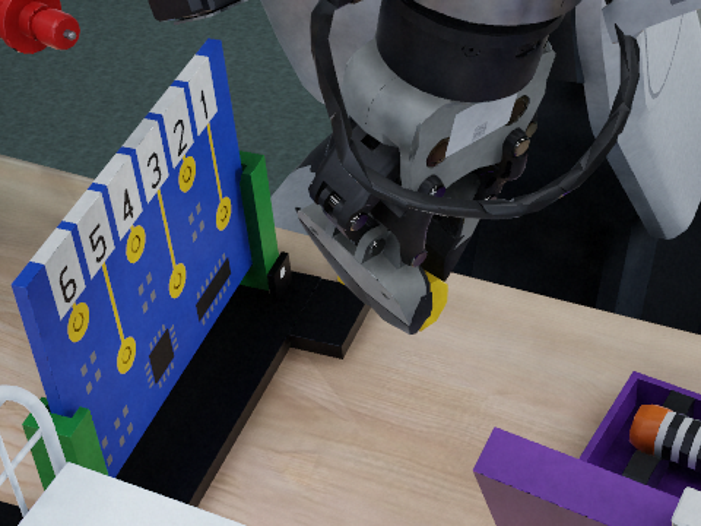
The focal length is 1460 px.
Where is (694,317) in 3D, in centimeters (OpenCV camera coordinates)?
(33.0, 5.3, 140.2)

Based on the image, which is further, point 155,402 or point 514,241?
point 514,241

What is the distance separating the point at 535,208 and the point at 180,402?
324 millimetres

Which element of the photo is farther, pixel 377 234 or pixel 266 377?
pixel 266 377

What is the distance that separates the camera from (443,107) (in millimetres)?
480

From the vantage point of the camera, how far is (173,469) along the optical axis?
703 mm

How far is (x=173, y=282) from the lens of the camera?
69.0 cm

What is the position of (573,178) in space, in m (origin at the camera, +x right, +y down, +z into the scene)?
(0.070, -0.026, 0.460)

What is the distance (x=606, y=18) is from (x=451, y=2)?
65 mm

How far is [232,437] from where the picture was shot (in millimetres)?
722

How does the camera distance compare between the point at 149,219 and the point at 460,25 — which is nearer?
the point at 460,25

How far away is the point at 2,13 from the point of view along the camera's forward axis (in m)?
0.567

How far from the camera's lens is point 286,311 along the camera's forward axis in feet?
2.556

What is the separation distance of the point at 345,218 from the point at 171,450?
24.8cm

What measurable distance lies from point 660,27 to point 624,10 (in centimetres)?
39.7

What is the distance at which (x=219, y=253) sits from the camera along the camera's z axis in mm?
735

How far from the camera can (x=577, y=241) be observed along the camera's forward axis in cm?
119.3

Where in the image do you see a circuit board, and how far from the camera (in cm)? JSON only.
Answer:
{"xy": [86, 295], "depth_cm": 61.4}
